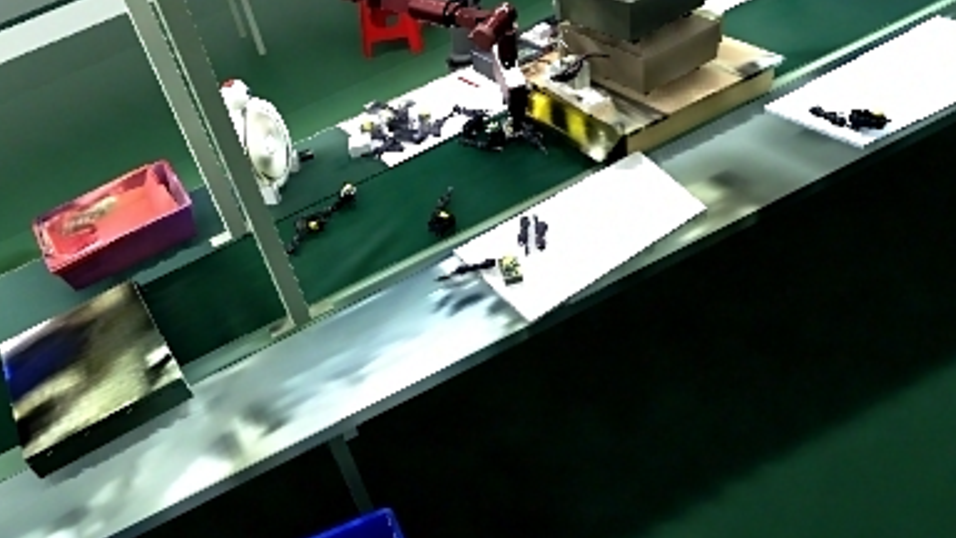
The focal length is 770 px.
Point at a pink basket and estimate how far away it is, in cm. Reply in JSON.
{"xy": [128, 215], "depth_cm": 215.0}
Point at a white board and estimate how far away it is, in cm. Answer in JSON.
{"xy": [922, 53], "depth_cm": 182.6}
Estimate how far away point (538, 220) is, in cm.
172.5
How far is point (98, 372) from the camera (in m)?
1.63
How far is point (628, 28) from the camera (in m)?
1.75
